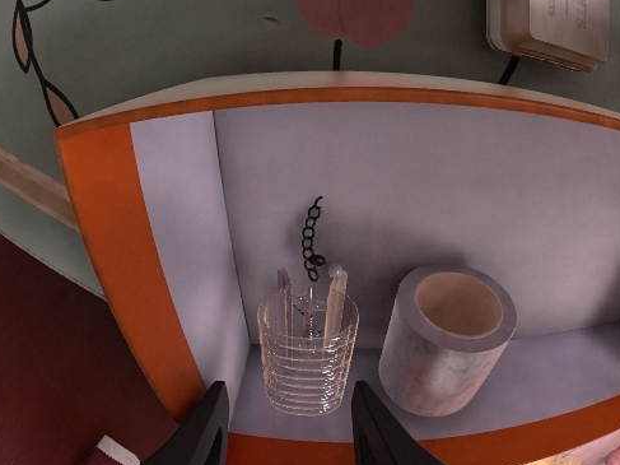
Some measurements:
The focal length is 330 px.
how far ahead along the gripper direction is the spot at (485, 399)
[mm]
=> 6 mm
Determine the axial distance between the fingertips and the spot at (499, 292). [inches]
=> 0.6 in
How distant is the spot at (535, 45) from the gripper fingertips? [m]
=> 0.128 m
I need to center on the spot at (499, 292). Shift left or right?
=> right
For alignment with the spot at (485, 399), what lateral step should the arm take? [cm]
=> 9.0 cm right
